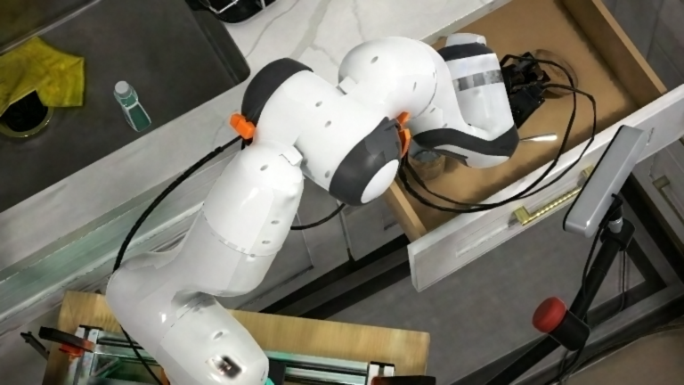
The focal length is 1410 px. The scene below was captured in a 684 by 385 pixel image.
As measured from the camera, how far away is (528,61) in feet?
7.310

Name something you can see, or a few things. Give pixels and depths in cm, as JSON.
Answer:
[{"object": "yellow rubber glove", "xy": [26, 61], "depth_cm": 250.1}, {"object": "bottle", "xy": [142, 122], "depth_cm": 242.6}]

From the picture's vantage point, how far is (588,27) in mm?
2388

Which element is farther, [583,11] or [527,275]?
[527,275]

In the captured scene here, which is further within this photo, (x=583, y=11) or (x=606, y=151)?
(x=583, y=11)

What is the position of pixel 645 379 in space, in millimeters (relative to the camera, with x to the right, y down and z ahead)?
(628, 386, 2927)

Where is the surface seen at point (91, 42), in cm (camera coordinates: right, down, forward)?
(-44.6, -26.7, 251.6)

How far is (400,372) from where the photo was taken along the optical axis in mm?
2196

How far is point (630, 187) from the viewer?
3.075 metres

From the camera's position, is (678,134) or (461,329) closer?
(678,134)

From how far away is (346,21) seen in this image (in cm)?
222.2

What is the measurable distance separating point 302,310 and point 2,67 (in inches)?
34.68

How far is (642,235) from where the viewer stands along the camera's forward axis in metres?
3.033

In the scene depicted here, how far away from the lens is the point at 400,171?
6.241 feet

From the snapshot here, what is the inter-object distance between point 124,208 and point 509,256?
3.698ft

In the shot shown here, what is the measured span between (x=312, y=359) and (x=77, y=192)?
17.35 inches

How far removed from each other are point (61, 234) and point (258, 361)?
481 mm

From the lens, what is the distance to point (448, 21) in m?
2.208
